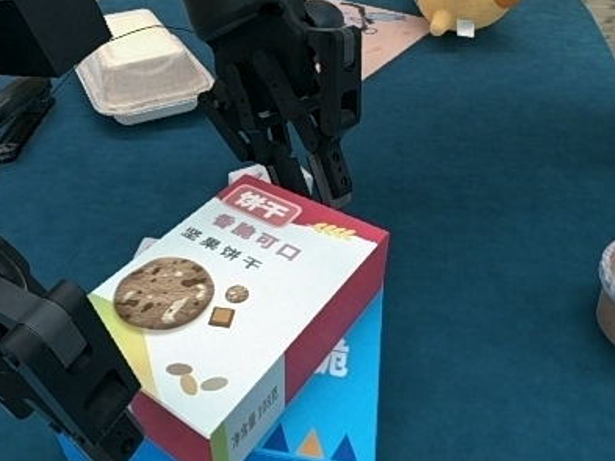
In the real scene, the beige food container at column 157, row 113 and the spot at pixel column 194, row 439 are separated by 41.6 cm, point to point.
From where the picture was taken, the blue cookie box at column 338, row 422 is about 30.4 cm away.
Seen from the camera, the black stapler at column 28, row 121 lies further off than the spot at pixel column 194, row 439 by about 33.3 cm.
